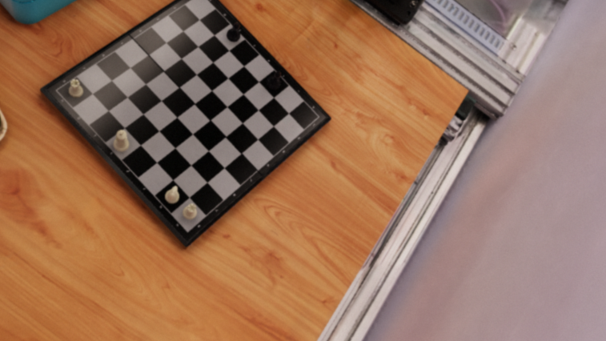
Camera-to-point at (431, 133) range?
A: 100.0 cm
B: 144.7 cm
A
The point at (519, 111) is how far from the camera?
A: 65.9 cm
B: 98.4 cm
B
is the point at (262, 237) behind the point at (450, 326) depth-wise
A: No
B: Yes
B
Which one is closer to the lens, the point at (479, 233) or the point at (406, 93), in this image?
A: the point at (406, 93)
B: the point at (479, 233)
B
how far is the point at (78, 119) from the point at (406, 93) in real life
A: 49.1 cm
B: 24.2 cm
A
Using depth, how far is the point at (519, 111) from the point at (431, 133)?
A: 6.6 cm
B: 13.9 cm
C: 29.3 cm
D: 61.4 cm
B
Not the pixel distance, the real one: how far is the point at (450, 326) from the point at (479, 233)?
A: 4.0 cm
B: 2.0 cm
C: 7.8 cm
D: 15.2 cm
D
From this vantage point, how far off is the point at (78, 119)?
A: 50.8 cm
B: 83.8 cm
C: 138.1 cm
B
